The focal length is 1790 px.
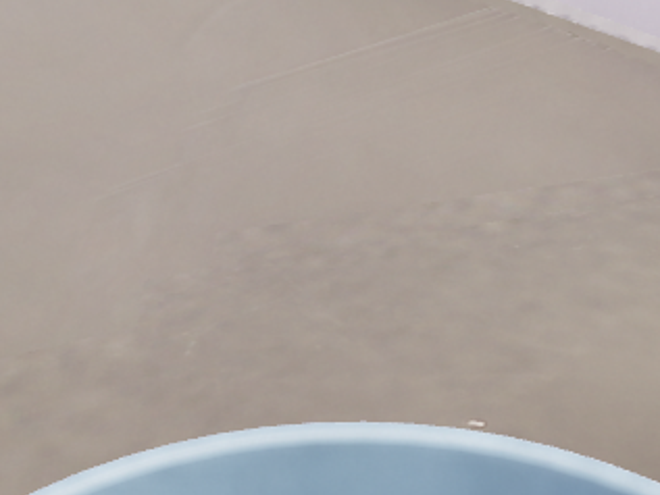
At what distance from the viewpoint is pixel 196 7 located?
55.9cm

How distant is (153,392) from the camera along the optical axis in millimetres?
399

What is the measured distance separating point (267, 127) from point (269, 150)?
0.49 inches

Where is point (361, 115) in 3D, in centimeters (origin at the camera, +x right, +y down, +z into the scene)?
(0.9, -3.7, 50.2)

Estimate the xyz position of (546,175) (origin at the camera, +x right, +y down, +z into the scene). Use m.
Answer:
(0.057, -0.019, 0.474)

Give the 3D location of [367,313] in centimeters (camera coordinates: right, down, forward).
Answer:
(0.9, 1.6, 42.3)

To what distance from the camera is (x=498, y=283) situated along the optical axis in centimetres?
43.3

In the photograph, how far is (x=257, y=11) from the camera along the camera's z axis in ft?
1.825

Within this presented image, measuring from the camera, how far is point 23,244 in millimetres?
449

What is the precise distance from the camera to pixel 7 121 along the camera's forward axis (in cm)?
50.0

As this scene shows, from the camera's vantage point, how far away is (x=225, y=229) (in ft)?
1.489

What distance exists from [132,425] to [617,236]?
0.450 ft

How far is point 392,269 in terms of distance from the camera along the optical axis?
43.8 cm

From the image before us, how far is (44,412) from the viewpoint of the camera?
393mm
